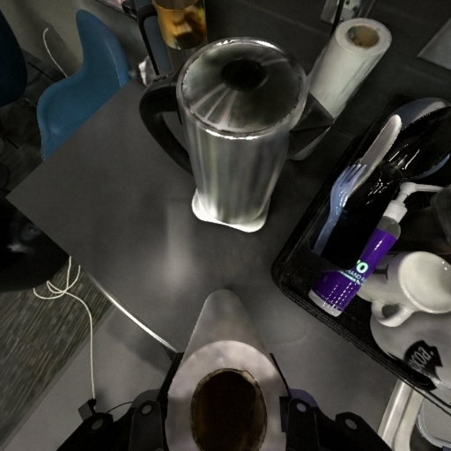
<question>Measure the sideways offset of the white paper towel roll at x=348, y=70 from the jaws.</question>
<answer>right 0.160 m</answer>
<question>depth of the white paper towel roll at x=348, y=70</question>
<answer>0.213 m</answer>
